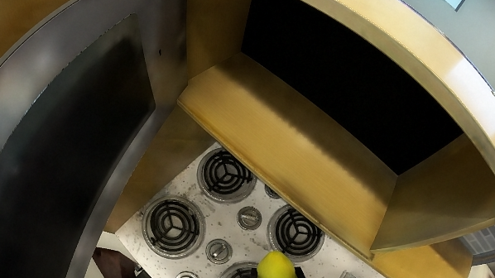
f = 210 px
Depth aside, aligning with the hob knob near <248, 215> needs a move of 0.04 metres to the left and 0.01 metres up.
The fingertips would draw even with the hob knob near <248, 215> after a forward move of 0.23 metres.
